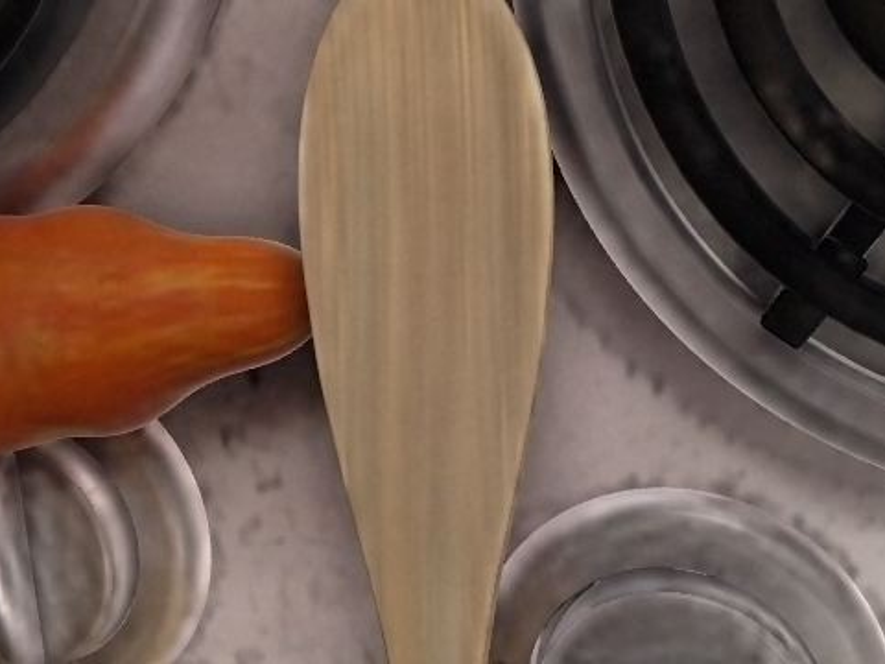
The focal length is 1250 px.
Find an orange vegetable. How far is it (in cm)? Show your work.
Pixel: (177, 312)
Edge pixels: (67, 206), (90, 436)
Apparent size = √((90 - 67)² + (436 - 206)²) = 231 px
Real size ≈ 2.9 cm
Distance = focal length · real size / apparent size = 1250 · 2.9 / 231 = 15.7 cm
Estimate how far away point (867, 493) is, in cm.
15.1
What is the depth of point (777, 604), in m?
0.15
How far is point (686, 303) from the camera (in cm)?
14.1
